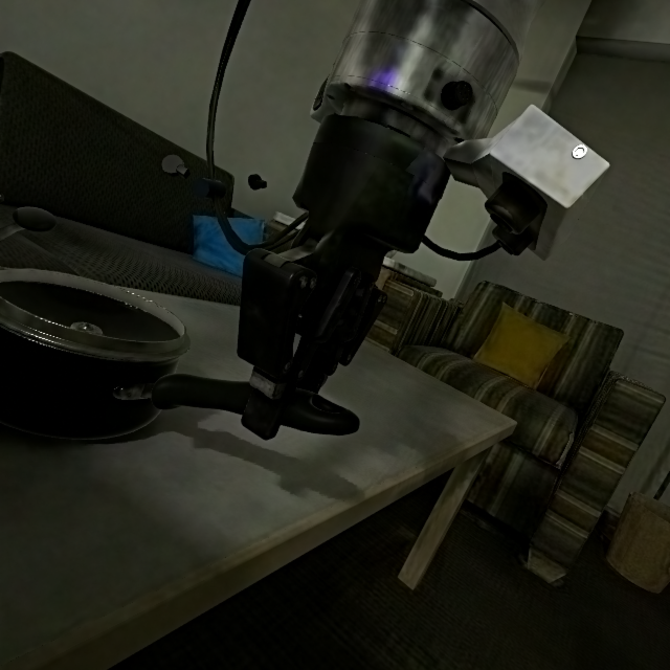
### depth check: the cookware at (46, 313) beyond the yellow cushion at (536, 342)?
no

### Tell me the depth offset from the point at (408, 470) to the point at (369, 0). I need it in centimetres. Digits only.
-28.5

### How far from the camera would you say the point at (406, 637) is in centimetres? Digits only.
87.0

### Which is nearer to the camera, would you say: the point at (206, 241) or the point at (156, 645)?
point at (156, 645)

